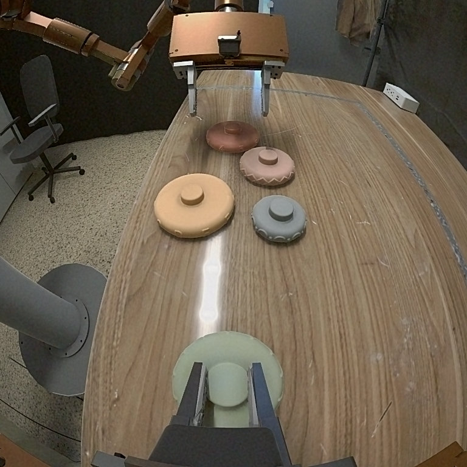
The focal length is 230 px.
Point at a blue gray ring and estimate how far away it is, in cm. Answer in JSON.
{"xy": [280, 212], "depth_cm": 22.9}
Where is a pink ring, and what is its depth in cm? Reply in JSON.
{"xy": [267, 167], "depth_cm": 28.6}
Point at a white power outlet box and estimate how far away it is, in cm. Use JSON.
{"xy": [402, 104], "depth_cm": 51.8}
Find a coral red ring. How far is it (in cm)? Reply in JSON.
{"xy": [239, 141], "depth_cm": 32.2}
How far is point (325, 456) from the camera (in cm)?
11.5
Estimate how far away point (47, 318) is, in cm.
48.4
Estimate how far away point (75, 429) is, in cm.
63.1
